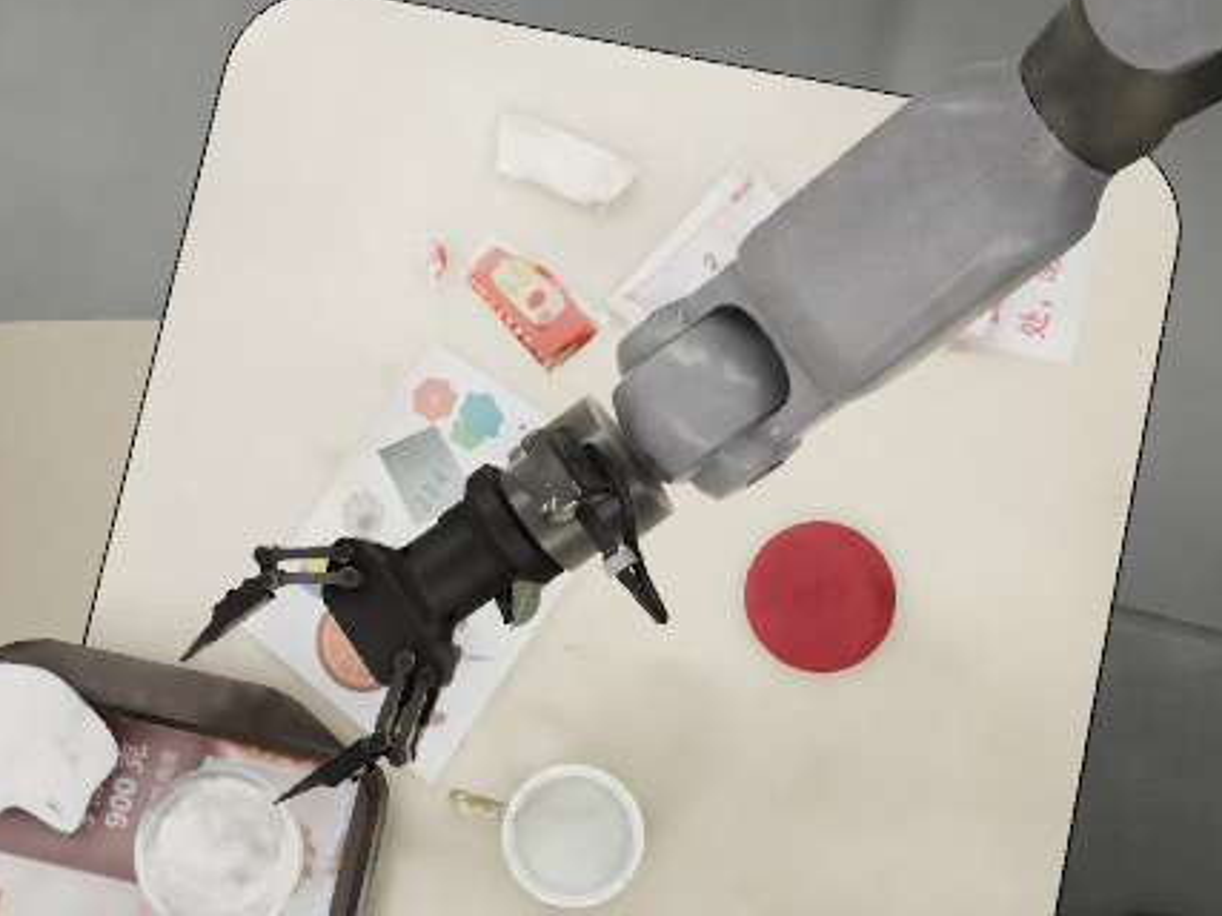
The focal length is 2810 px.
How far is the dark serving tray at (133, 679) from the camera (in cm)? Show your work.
Real span ≈ 3.5 cm
Edge pixels: (154, 723), (167, 664)
Apparent span = sqrt((167 - 154)^2 + (723 - 664)^2) = 60 px
Depth = focal length * real span / apparent span = 2810 * 3.5 / 60 = 163.9 cm
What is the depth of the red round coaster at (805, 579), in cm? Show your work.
Real span ≈ 8.9 cm
Edge pixels: (819, 520), (819, 672)
Apparent span = 672 - 520 = 152 px
Depth = focal length * real span / apparent span = 2810 * 8.9 / 152 = 164.5 cm
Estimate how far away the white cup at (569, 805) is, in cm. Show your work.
Real span ≈ 7.5 cm
Edge pixels: (509, 864), (604, 773)
Apparent span = sqrt((604 - 509)^2 + (864 - 773)^2) = 132 px
Depth = focal length * real span / apparent span = 2810 * 7.5 / 132 = 159.7 cm
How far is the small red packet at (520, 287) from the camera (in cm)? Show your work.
Real span ≈ 8.8 cm
Edge pixels: (479, 246), (582, 349)
Apparent span = sqrt((582 - 479)^2 + (349 - 246)^2) = 146 px
Depth = focal length * real span / apparent span = 2810 * 8.8 / 146 = 169.4 cm
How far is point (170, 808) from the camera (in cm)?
150.8
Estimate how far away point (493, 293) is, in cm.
167.8
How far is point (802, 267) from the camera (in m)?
1.331
